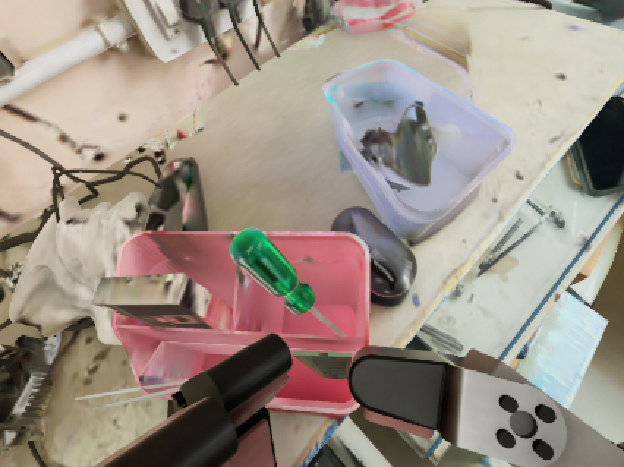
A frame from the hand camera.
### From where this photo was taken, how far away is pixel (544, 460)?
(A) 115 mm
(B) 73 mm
(B)

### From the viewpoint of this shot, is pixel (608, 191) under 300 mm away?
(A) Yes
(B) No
(B)

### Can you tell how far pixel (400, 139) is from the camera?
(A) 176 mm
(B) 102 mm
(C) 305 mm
(C)

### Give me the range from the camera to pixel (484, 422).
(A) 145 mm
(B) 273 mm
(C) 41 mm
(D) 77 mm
(D)

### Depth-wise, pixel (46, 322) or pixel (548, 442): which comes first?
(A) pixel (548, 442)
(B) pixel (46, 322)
(A)

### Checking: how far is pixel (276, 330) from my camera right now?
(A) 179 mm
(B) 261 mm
(B)

